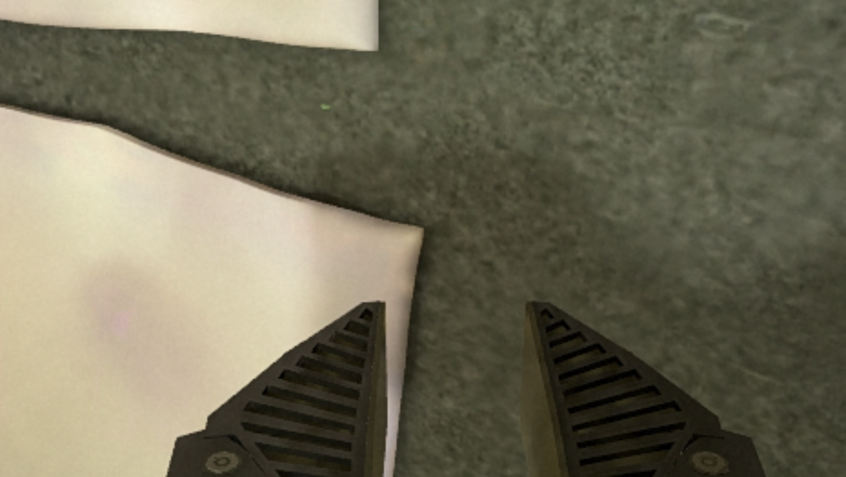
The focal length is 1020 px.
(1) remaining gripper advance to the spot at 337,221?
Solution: That'd be 18.6 cm.
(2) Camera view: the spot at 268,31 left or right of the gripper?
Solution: left
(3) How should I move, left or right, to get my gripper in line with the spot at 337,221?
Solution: The spot at 337,221? left.
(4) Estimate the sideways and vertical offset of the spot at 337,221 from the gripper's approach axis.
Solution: Move 3.7 cm left and 5.2 cm down.
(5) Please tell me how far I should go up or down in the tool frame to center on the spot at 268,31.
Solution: You'd move 1.6 cm up.
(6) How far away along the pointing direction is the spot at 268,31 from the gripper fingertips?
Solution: 19.7 cm or so.
